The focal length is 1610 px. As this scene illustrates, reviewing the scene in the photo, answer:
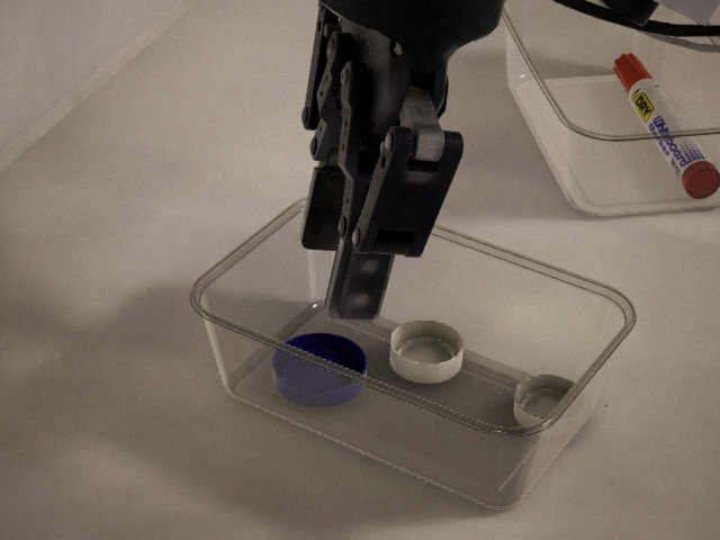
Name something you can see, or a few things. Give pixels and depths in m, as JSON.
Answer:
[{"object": "white cap", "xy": [440, 354], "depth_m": 0.719}, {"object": "whiteboard marker", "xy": [655, 118], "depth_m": 0.872}]

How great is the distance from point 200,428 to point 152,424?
21 millimetres

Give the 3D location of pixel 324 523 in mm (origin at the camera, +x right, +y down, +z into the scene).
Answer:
(-14, 100, 635)

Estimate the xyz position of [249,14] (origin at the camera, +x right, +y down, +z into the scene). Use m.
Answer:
(-0.070, -0.161, 1.010)

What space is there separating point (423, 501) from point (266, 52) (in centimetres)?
40.0

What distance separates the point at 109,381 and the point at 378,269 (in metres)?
0.150

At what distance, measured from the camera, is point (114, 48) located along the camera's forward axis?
946 mm

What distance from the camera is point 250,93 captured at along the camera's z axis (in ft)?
3.032

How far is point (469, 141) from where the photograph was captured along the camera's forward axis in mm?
885

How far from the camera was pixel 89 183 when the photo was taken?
0.840 metres

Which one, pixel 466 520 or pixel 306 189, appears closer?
pixel 466 520

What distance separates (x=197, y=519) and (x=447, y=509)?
9.9cm

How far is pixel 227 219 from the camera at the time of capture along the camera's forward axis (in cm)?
81.4

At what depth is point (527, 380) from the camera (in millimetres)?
693

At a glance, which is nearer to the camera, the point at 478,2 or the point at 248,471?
the point at 478,2

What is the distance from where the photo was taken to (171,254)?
2.584 feet

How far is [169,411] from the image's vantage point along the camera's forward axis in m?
0.690

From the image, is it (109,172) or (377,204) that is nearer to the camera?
(377,204)
